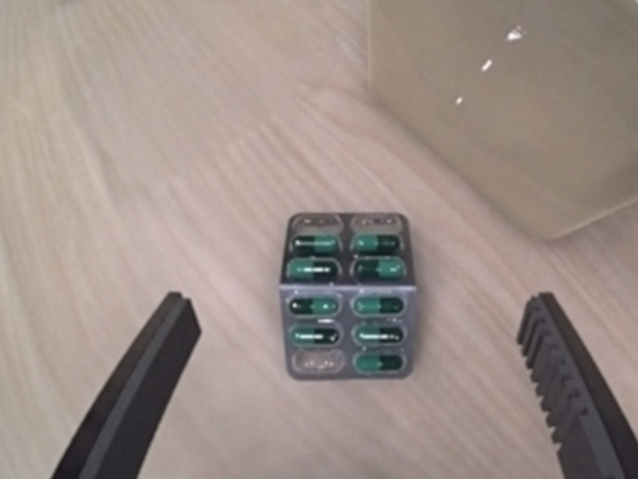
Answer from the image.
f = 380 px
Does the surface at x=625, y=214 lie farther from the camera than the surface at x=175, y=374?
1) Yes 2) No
1

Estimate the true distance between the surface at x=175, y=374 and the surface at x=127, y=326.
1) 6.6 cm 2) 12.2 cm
2

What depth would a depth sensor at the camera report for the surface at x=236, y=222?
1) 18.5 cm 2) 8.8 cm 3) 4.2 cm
1

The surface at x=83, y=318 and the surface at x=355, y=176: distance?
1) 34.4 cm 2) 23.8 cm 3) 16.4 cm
3

